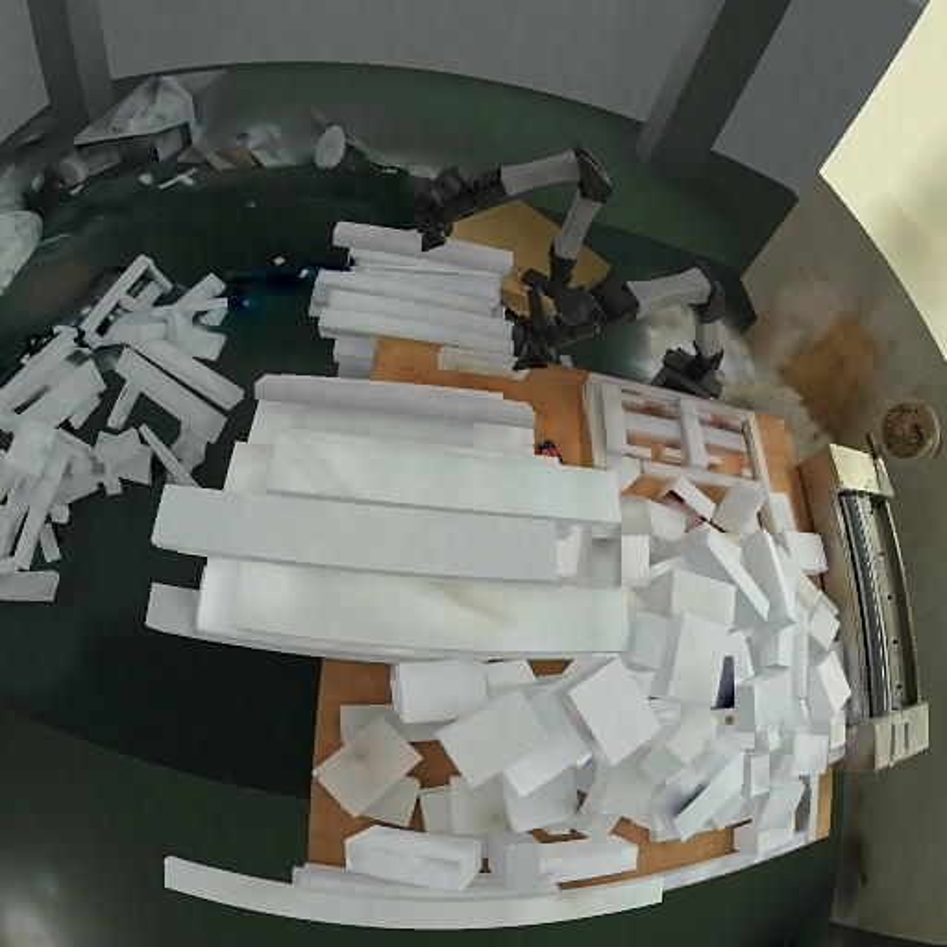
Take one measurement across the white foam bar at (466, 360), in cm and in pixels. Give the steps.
Physical span: about 16.1 cm
Edges: (438, 357), (512, 366)
Span in the image = sqrt((512 - 438)^2 + (366 - 357)^2) = 75 px
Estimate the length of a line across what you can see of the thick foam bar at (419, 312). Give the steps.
Physical span: about 47.6 cm
Edges: (329, 297), (512, 329)
Span in the image = sqrt((512 - 329)^2 + (329 - 297)^2) = 186 px
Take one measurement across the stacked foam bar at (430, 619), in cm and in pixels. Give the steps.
Physical span: about 8.3 cm
Edges: (428, 650), (434, 580)
Span in the image = sqrt((434 - 428)^2 + (650 - 580)^2) = 70 px
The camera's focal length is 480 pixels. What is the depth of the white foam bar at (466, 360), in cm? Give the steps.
Depth = focal length * physical span / span in the image = 480 * 16.1 / 75 = 103.0 cm
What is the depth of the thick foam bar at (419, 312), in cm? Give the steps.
Depth = focal length * physical span / span in the image = 480 * 47.6 / 186 = 122.8 cm
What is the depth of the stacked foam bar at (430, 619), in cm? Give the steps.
Depth = focal length * physical span / span in the image = 480 * 8.3 / 70 = 56.9 cm
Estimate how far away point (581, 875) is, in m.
0.601
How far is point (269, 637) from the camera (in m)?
0.512
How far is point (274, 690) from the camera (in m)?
1.282
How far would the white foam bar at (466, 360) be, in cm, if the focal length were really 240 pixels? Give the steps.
Depth = focal length * physical span / span in the image = 240 * 16.1 / 75 = 51.5 cm
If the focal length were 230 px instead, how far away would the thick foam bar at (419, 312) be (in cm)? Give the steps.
Depth = focal length * physical span / span in the image = 230 * 47.6 / 186 = 58.9 cm
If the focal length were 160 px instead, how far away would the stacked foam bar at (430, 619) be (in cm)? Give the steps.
Depth = focal length * physical span / span in the image = 160 * 8.3 / 70 = 19.0 cm
